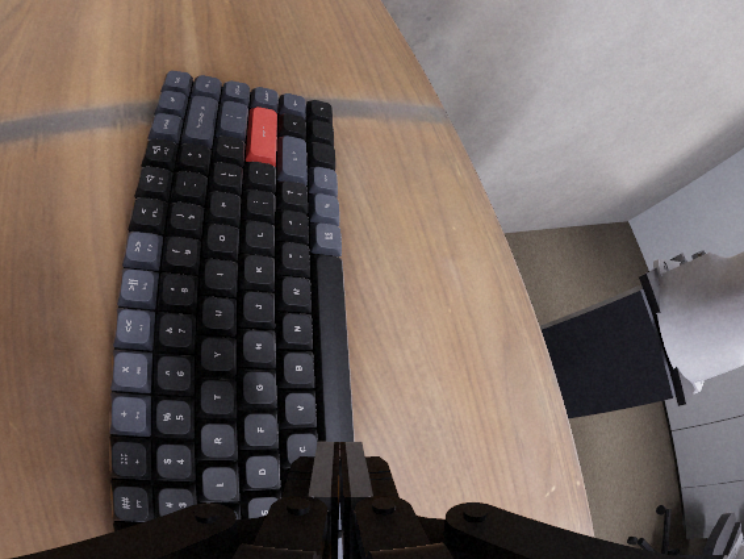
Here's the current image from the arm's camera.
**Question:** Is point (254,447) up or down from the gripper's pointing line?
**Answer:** Down

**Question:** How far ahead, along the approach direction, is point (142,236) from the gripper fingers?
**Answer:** 0.064 m

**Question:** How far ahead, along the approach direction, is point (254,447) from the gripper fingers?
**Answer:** 0.056 m

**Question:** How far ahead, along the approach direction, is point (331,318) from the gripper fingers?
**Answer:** 0.092 m

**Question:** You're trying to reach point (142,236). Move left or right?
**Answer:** Left

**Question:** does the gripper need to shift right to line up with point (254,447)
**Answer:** Nope

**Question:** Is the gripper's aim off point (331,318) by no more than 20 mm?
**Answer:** Nope

